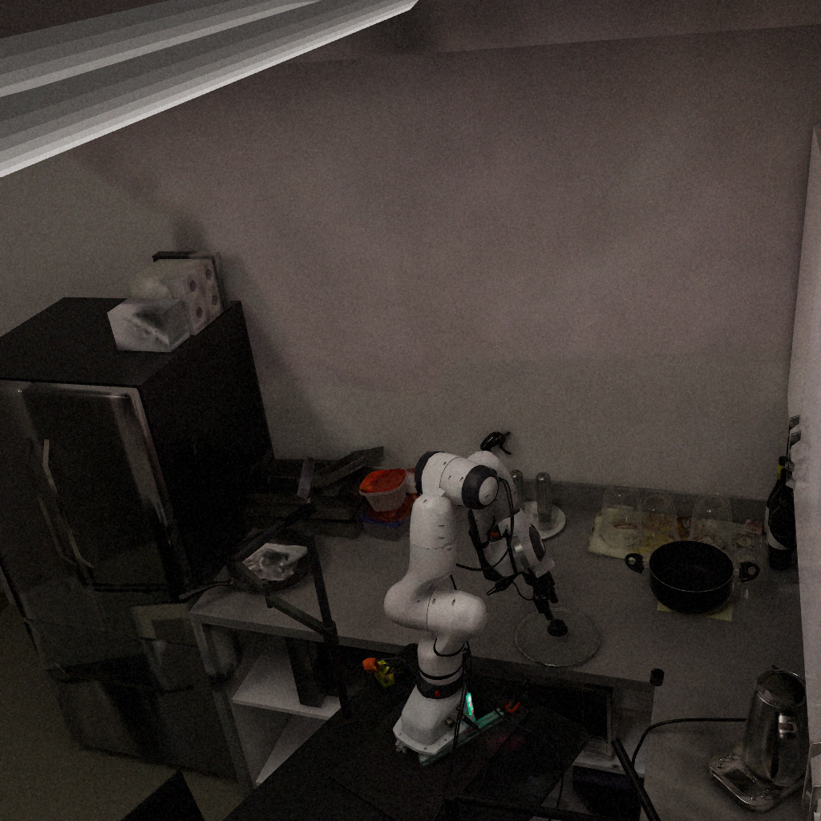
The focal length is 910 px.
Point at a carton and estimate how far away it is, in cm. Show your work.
Pixel: (156, 330)
Edge pixels: (110, 325), (186, 325)
Apparent size = 186 - 110 = 76 px
Real size ≈ 23.6 cm
Distance = focal length · real size / apparent size = 910 · 23.6 / 76 = 282.6 cm
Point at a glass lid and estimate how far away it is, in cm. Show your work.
Pixel: (576, 628)
Edge pixels: (514, 637), (600, 637)
Apparent size = 600 - 514 = 86 px
Real size ≈ 24.6 cm
Distance = focal length · real size / apparent size = 910 · 24.6 / 86 = 260.3 cm
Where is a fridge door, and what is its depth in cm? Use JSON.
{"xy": [98, 477], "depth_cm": 283.6}
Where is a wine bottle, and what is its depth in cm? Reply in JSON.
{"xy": [785, 526], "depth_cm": 272.4}
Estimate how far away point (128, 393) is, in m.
2.654
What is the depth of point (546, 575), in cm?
253.7
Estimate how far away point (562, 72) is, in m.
2.531
